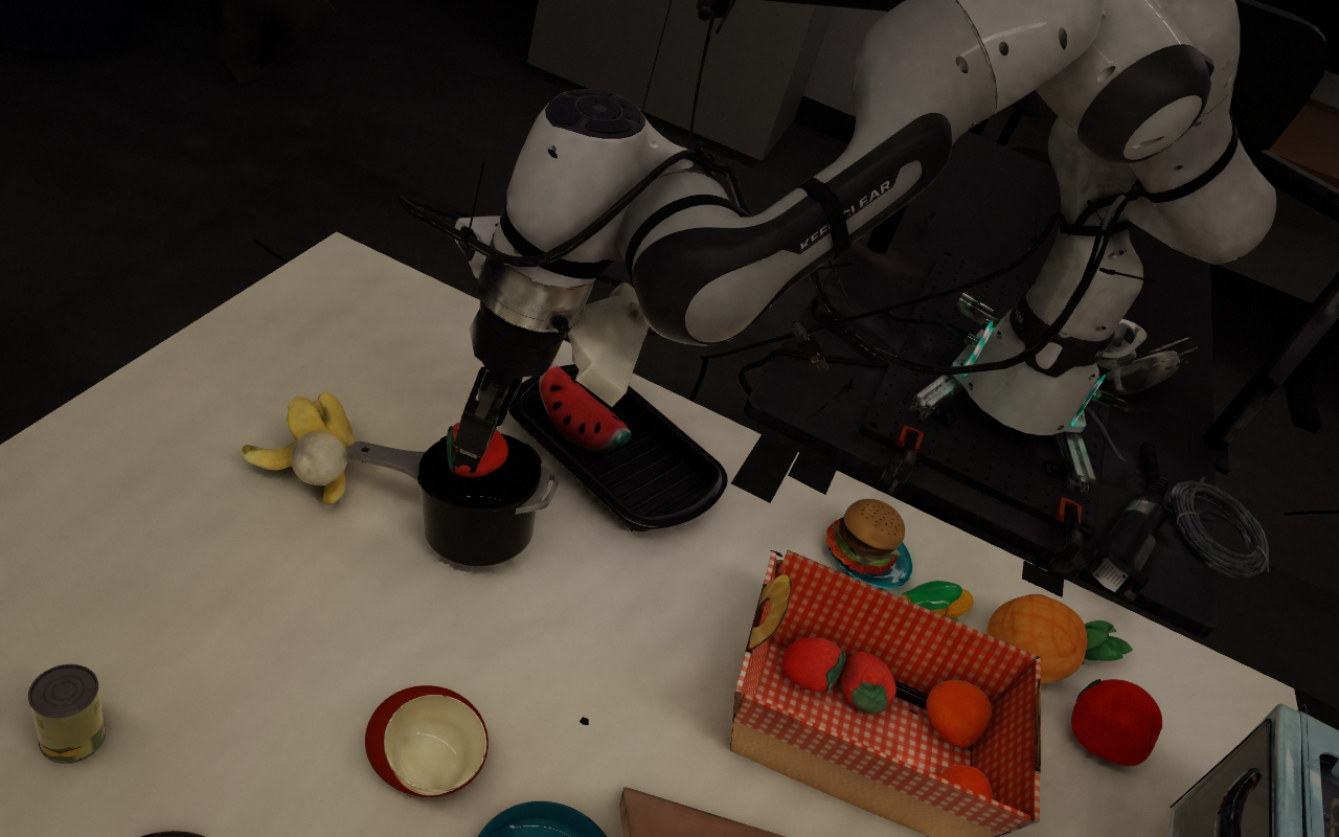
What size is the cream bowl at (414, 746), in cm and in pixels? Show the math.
Physical size ≈ 7.6 cm
Opposite edges: (390, 766), (480, 720)
Size in pixels = sqrt((480 - 390)^2 + (766 - 720)^2) = 101 px
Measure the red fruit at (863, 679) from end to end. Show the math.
Physical size ≈ 5.3 cm
Opposite edges: (847, 662), (889, 705)
Size in pixels = sqrt((889 - 847)^2 + (705 - 662)^2) = 60 px
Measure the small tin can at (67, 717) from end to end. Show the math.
Physical size ≈ 7.5 cm
Opposite edges: (59, 665), (74, 762)
Size in pixels = sqrt((74 - 59)^2 + (762 - 665)^2) = 98 px
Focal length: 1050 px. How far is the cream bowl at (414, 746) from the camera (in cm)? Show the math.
Distance from the camera = focal length * physical size / size in pixels = 1050 * 7.6 / 101 = 79.0 cm
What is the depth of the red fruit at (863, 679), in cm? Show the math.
Distance from the camera = focal length * physical size / size in pixels = 1050 * 5.3 / 60 = 92.8 cm
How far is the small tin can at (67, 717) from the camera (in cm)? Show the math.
Distance from the camera = focal length * physical size / size in pixels = 1050 * 7.5 / 98 = 80.4 cm
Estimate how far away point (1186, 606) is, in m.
1.217
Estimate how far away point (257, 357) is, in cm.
114.0
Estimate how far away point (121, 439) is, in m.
1.006
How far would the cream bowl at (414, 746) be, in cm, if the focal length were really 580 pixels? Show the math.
Distance from the camera = focal length * physical size / size in pixels = 580 * 7.6 / 101 = 43.6 cm
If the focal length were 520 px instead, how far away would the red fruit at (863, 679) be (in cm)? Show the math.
Distance from the camera = focal length * physical size / size in pixels = 520 * 5.3 / 60 = 45.9 cm
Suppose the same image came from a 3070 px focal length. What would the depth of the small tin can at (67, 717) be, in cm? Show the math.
Distance from the camera = focal length * physical size / size in pixels = 3070 * 7.5 / 98 = 234.9 cm
